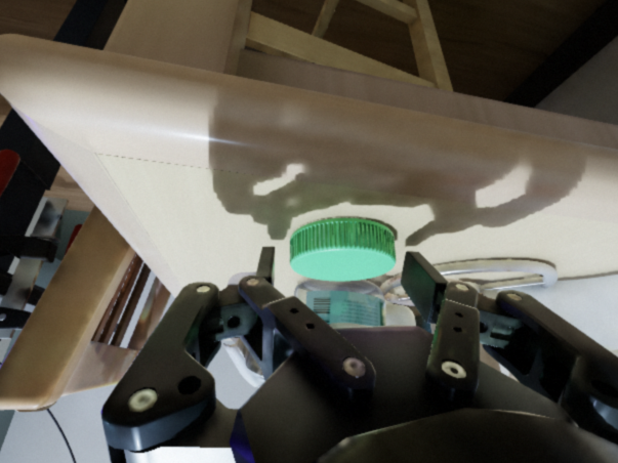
[request] Determine whether the surface at (x=196, y=373) or the green lid near (x=359, y=240) is closer to the camera.
[reply] The surface at (x=196, y=373), by the look of it.
[request] depth of the surface at (x=472, y=22)
[reply] Around 79.7 cm.
[request] Checking: how far is the surface at (x=220, y=405) from my camera right now?
[reply] About 7.7 cm from the camera.
[request] what depth is the surface at (x=520, y=10) at
[reply] The surface at (x=520, y=10) sits about 77.2 cm away.
[request] I'd like to know the distance between the surface at (x=500, y=374) and the green lid near (x=359, y=240).
[reply] It's about 7.6 cm.
[request] Depth comparison between the surface at (x=338, y=368) and the surface at (x=612, y=31): which is farther?
[reply] The more distant is the surface at (x=612, y=31).
[request] Can you estimate how far the surface at (x=520, y=10) is from the surface at (x=220, y=405)?
[reply] Somewhere around 108.7 cm.
[request] From this vantage point, how far off is the surface at (x=500, y=374)?
[reply] The camera is 8.6 cm from the surface at (x=500, y=374).
